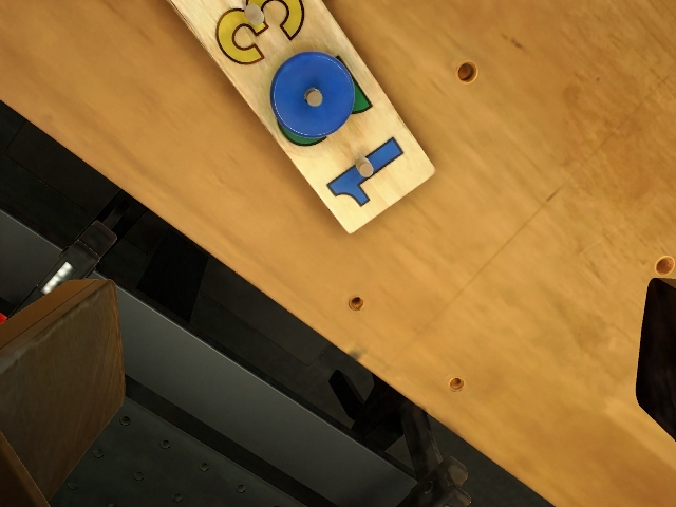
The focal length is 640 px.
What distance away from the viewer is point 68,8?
0.929ft

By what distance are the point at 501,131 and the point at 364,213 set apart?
0.080 metres

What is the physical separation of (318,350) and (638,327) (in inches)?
30.18

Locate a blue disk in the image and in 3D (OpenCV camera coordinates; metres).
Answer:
(318,125), at (-0.009, -0.058, 0.287)

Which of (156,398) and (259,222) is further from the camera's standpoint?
(156,398)

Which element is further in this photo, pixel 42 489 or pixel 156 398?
pixel 156 398

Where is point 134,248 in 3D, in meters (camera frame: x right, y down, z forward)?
(-0.361, -0.008, 1.130)

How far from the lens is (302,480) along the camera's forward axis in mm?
378

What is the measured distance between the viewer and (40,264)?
0.319 m

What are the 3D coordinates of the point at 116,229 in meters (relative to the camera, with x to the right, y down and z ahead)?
(-0.129, -0.014, 0.372)

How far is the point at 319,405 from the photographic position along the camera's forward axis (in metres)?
1.273

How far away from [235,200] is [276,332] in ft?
2.540

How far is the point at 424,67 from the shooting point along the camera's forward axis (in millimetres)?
305

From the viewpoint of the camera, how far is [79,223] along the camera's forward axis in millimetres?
1105

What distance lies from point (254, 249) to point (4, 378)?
10.27 inches

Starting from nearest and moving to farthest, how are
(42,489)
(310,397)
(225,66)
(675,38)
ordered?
1. (42,489)
2. (225,66)
3. (675,38)
4. (310,397)

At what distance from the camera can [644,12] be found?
30.6 cm

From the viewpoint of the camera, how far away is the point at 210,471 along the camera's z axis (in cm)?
35.5
